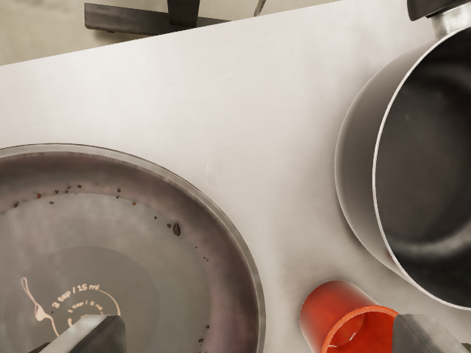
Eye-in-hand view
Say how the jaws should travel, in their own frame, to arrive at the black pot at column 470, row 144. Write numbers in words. twenty-two centimetres right, five centimetres up and thirty-four centimetres forward
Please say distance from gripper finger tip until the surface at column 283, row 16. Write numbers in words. thirty-four centimetres
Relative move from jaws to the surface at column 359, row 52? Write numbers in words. nine centimetres right, fourteen centimetres up and thirty-one centimetres forward
